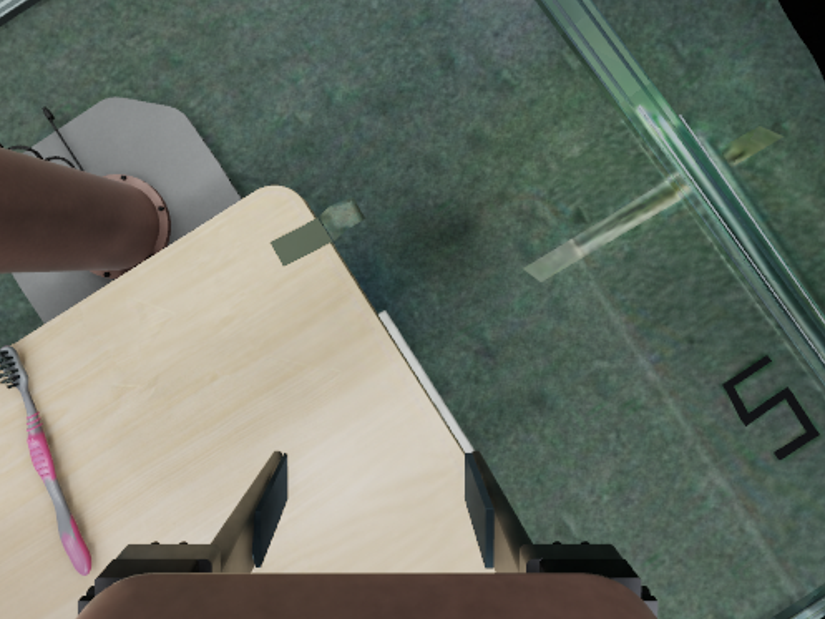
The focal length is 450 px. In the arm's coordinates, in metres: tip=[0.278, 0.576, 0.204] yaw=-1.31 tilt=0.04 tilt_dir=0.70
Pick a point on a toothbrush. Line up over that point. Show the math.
Toothbrush: at (35, 437)
Going straight down, the gripper lands at: (384, 386)
Gap right in the image: about -0.260 m
Gap up in the image: about -0.035 m
Image right, in the arm's axes = (cos(yaw), sin(yaw)) = (cos(-1.31), sin(-1.31)) = (0.258, -0.966)
Image up, in the arm's axes = (-sin(yaw), cos(yaw)) = (0.966, 0.258)
Move = gap right * image right + gap up * image up = -0.260 * (0.258, -0.966) + (-0.035) * (0.966, 0.258) = (-0.101, 0.242) m
New position = tip + move = (0.278, 0.576) + (-0.101, 0.242) = (0.177, 0.818) m
Length of the move = sqrt((-0.101)^2 + 0.242^2) = 0.262 m
Lined up before the move (within 0.02 m)? 0.262 >= 0.02, so no
